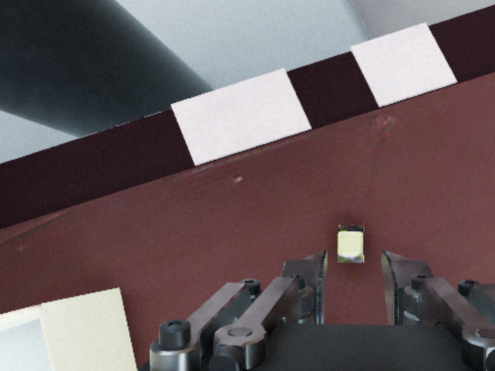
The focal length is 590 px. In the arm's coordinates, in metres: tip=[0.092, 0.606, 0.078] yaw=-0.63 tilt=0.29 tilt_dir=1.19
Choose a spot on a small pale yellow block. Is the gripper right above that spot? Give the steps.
Small pale yellow block: pixel (354, 247)
Where the gripper would land: (356, 257)
Error right in the picture ≈ -0.002 m
Error up in the picture ≈ 0.004 m
Picture right, in the arm's axes = (cos(yaw), sin(yaw)) = (cos(-0.63), sin(-0.63)) = (0.808, -0.589)
Picture up, in the arm's axes = (-sin(yaw), cos(yaw)) = (0.589, 0.808)
Move = error right * picture right + error up * picture up = -0.002 * (0.808, -0.589) + 0.004 * (0.589, 0.808) = (0.001, 0.004) m
Target = tip + move = (0.092, 0.606) + (0.001, 0.004) = (0.093, 0.610) m
Distance to move = sqrt(0.001^2 + 0.004^2) = 0.004 m
Lined up (within 0.02 m)? 0.004 < 0.02, so yes
